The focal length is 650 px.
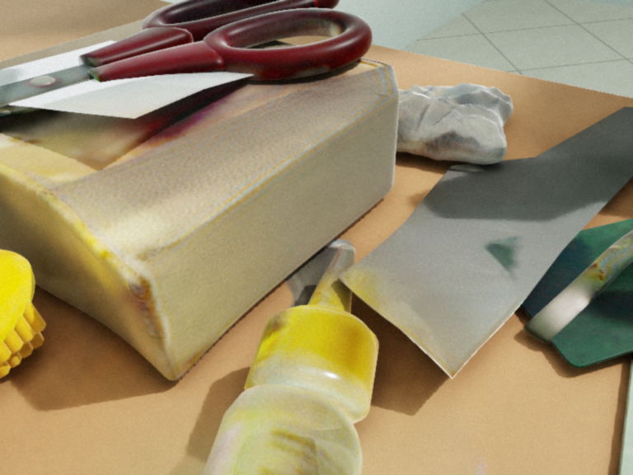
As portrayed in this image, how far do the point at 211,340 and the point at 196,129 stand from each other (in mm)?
65

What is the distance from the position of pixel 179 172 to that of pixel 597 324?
119 millimetres

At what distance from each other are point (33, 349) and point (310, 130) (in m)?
0.101

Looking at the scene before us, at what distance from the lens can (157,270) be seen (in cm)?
14.9

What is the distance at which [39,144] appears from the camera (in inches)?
7.66

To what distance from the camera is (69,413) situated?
6.44 inches

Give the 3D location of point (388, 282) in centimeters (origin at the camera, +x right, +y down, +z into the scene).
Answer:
(1.9, 1.2, 17.2)

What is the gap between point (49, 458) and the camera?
15.3 cm

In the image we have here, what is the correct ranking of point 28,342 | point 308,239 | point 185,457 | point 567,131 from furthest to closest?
point 567,131, point 308,239, point 28,342, point 185,457

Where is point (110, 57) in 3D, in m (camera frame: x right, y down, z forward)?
(-0.073, -0.064, 0.232)

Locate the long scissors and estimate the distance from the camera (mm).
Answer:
[187,33], 251 mm

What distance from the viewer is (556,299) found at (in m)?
0.180

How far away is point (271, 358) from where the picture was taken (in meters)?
0.143

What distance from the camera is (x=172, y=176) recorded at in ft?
0.583

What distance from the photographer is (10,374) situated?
175 millimetres

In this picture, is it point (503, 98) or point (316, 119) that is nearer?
point (316, 119)

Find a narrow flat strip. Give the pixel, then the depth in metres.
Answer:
(623,252), 0.191 metres

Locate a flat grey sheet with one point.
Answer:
(472, 293)

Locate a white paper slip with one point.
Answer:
(161, 94)

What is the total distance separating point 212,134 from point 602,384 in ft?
0.414

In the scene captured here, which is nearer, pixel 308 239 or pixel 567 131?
pixel 308 239
